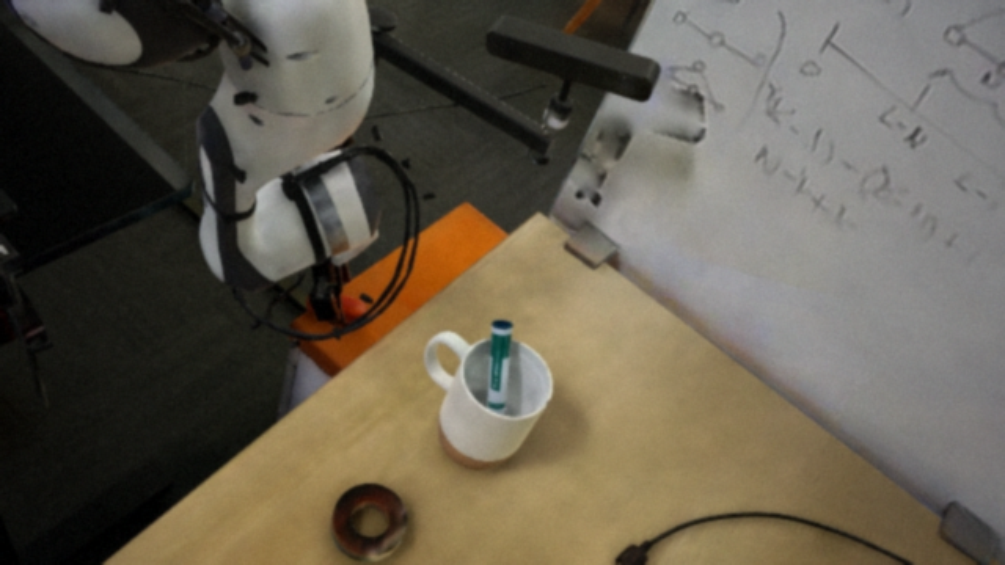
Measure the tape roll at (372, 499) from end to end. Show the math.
Real size ≈ 6.8 cm
Edges: (350, 558), (386, 487)
Apparent size = √((386 − 350)² + (558 − 487)²) = 80 px
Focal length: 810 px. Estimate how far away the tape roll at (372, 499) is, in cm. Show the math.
Depth = focal length × real size / apparent size = 810 × 6.8 / 80 = 68.8 cm
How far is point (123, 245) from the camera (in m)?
1.762
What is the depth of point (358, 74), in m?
0.586
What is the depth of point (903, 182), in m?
0.804
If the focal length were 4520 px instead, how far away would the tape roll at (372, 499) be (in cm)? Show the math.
Depth = focal length × real size / apparent size = 4520 × 6.8 / 80 = 384.2 cm
